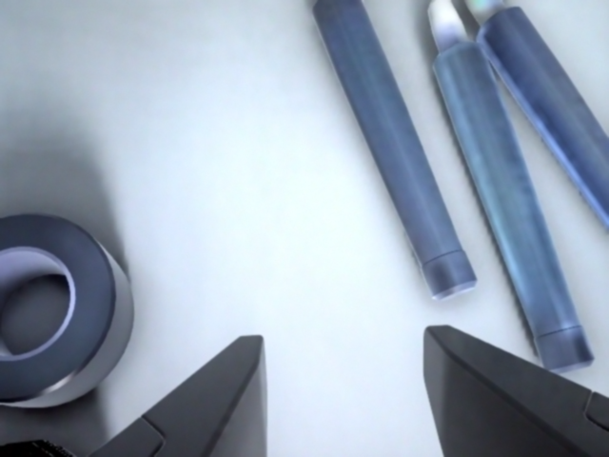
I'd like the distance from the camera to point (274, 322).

0.180 m

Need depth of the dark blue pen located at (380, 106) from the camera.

0.186 m

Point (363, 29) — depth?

0.194 m

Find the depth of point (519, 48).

0.195 m

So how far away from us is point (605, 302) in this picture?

0.186 m

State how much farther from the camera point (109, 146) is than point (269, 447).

0.027 m

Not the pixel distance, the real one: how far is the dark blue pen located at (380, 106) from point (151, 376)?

0.102 m

